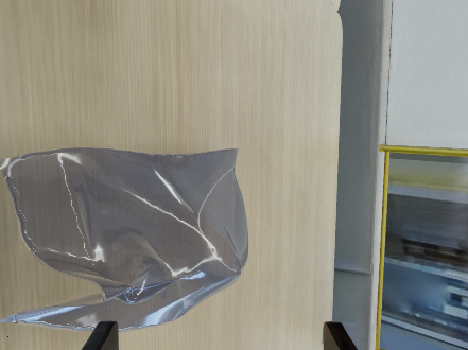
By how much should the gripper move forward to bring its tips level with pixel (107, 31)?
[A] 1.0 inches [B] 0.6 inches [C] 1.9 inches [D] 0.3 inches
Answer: [C]
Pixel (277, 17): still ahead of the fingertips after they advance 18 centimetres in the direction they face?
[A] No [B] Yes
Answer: [B]
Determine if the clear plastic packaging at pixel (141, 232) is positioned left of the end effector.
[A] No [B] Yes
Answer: [B]
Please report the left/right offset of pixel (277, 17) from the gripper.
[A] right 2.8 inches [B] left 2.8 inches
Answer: [A]
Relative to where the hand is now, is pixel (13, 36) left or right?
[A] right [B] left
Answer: [B]
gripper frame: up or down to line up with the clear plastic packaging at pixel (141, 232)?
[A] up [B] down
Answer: [A]
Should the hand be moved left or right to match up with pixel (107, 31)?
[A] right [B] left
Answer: [B]
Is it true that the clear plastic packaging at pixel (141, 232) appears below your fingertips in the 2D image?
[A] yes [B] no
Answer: [B]
